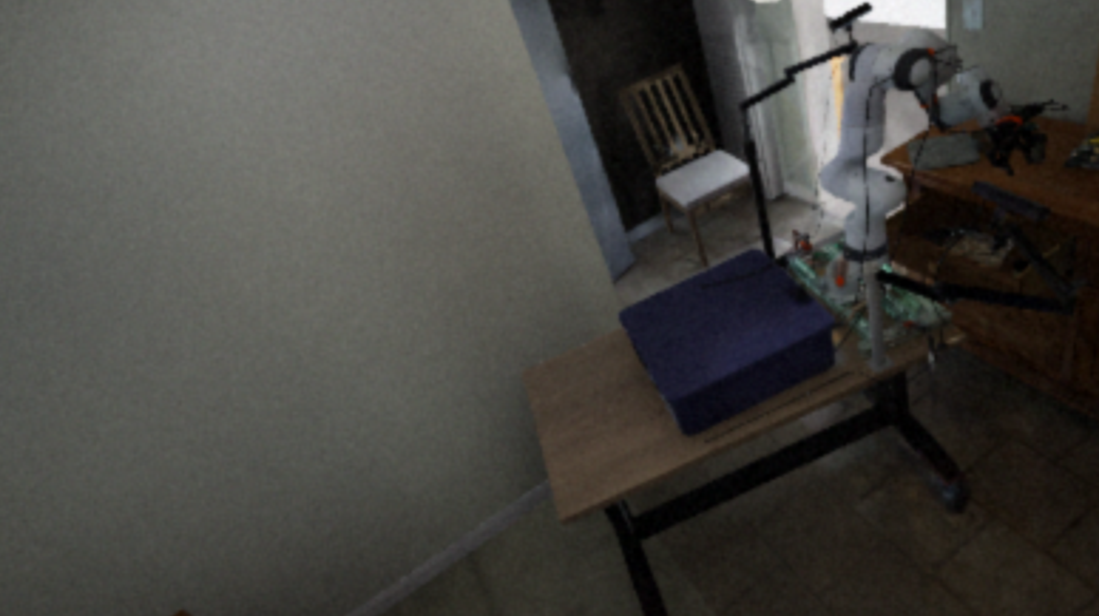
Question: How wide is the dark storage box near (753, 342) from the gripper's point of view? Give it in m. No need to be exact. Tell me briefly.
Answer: About 0.5 m, judging by the image.

